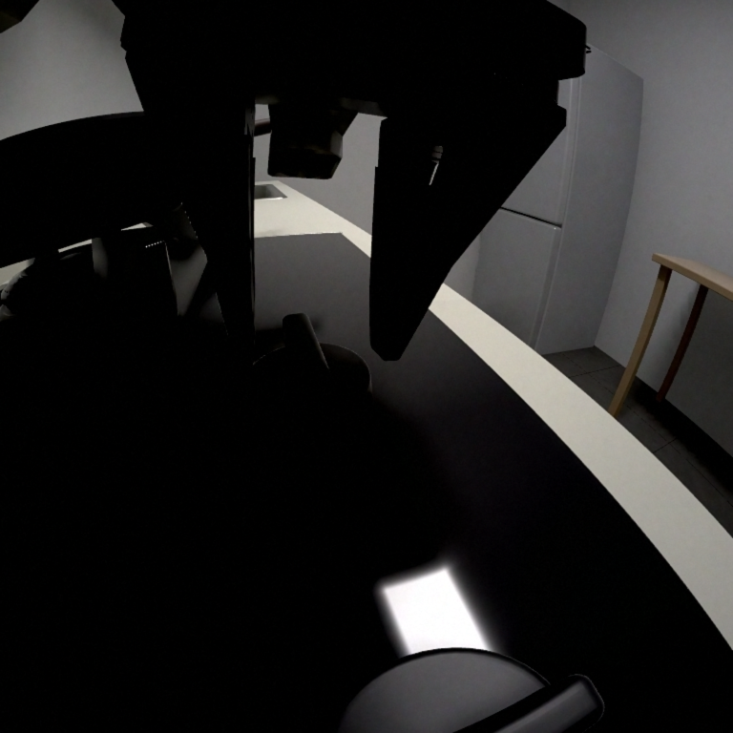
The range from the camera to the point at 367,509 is 9.4 cm.
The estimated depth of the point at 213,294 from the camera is 22.6 cm.
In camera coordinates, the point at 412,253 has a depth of 8.3 cm.
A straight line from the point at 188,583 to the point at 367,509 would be 5.1 cm long.
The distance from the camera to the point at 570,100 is 112.4 cm.
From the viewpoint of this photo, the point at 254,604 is 6.8 cm away.
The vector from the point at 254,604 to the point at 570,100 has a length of 184.2 cm.
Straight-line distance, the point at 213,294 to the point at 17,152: 15.4 cm.
